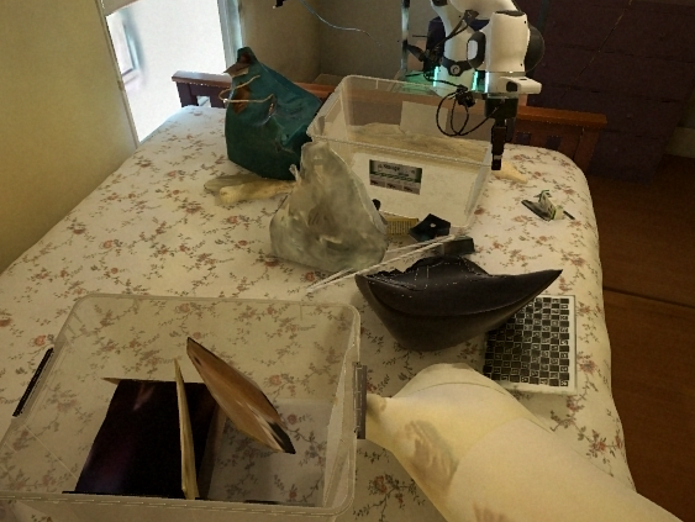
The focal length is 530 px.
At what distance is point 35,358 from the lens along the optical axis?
4.127ft

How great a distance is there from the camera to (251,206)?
1672 millimetres

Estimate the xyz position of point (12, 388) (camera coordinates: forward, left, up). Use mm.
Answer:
(1197, 753, -286)

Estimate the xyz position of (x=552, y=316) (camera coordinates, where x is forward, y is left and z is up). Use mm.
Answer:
(1281, -489, -133)

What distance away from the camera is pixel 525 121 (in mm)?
1887

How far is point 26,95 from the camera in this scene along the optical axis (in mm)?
1534

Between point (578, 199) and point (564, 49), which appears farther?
point (564, 49)

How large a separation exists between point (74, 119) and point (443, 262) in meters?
1.280

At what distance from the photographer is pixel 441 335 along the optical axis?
1128 mm

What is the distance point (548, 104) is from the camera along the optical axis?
9.889 ft

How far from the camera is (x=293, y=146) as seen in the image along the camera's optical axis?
61.63 inches

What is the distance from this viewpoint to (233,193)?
5.478 ft

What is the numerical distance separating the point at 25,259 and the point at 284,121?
0.833m

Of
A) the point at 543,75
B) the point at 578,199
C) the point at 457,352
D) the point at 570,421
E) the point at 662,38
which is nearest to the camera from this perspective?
the point at 570,421

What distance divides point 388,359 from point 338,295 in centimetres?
24.2

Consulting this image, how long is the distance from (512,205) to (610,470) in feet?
2.764

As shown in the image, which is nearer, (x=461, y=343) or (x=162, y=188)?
(x=461, y=343)

